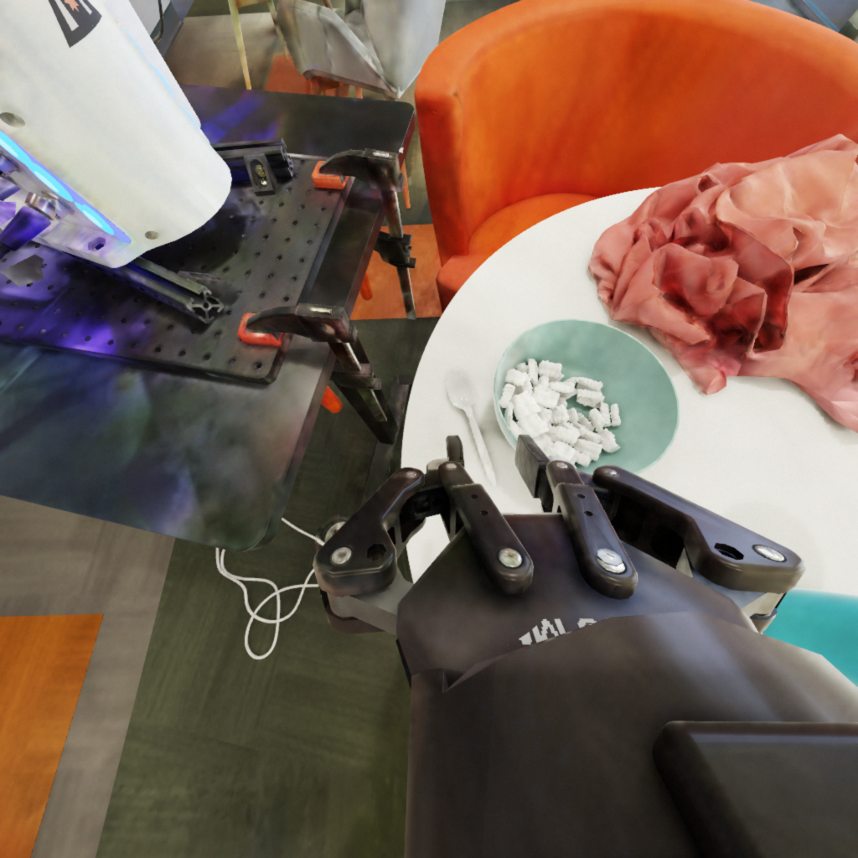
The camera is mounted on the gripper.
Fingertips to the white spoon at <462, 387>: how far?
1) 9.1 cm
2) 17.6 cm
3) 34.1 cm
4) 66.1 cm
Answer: 2) 17.6 cm
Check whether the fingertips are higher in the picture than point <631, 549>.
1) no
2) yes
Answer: 2) yes
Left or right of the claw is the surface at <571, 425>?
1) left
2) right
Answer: 2) right
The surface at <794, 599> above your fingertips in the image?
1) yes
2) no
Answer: 2) no
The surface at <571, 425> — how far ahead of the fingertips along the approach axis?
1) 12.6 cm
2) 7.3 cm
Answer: 1) 12.6 cm
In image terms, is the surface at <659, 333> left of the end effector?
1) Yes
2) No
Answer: 2) No
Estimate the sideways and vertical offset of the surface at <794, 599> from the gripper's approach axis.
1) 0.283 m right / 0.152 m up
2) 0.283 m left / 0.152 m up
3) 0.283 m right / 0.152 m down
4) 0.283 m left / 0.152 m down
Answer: 3) 0.283 m right / 0.152 m down
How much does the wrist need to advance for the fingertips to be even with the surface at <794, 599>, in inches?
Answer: 0.5 in
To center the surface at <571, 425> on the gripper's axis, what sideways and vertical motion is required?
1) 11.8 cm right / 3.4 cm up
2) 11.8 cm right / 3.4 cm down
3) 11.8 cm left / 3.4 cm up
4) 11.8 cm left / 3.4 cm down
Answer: 2) 11.8 cm right / 3.4 cm down
